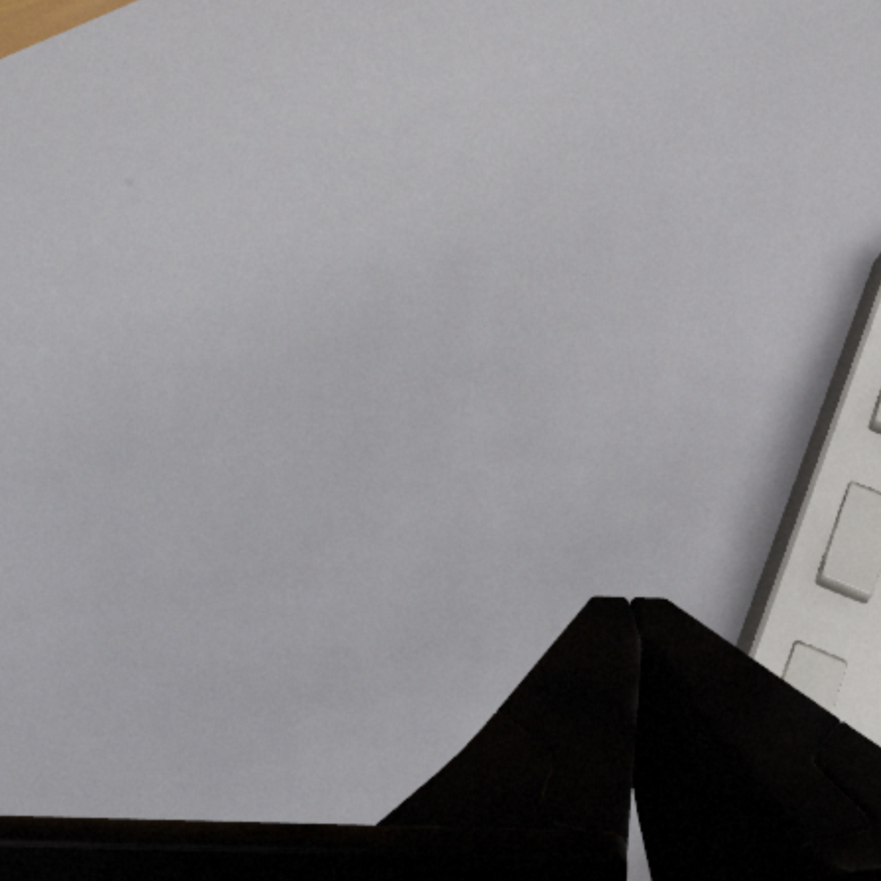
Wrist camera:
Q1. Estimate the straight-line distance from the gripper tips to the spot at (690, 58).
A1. 25.6 cm

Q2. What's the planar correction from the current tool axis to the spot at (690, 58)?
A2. right: 4.1 cm and up: 8.2 cm

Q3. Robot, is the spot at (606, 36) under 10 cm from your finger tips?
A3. no

